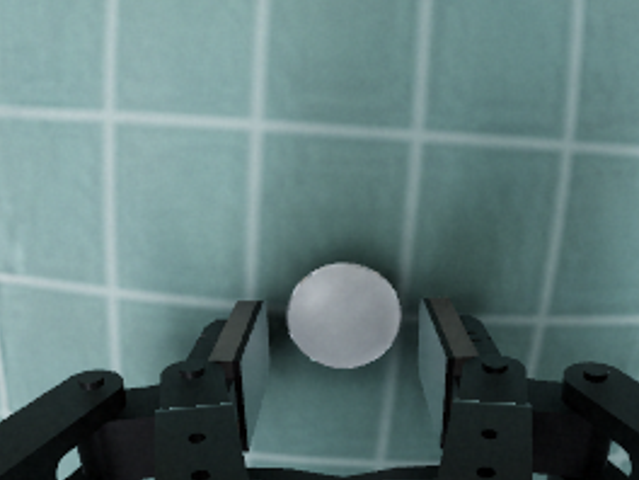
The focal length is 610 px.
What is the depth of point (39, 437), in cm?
8.5
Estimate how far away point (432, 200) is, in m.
0.147
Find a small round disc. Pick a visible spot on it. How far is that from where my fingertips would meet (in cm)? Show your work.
Where the fingertips would meet: at (343, 343), depth: about 14.8 cm
Small round disc: at (357, 313), depth: about 14.7 cm
Forward = object depth - fingertip depth = 14.7 - 14.8 = -0.1 cm
Right of the fingertips: about 0.3 cm
Down from the fingertips: about -0.8 cm
Total distance = sqrt(forward^2 + right^2 + down^2) = sqrt((-0.1)^2 + 0.3^2 + (-0.8)^2) = 0.9 cm
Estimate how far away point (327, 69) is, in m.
0.141
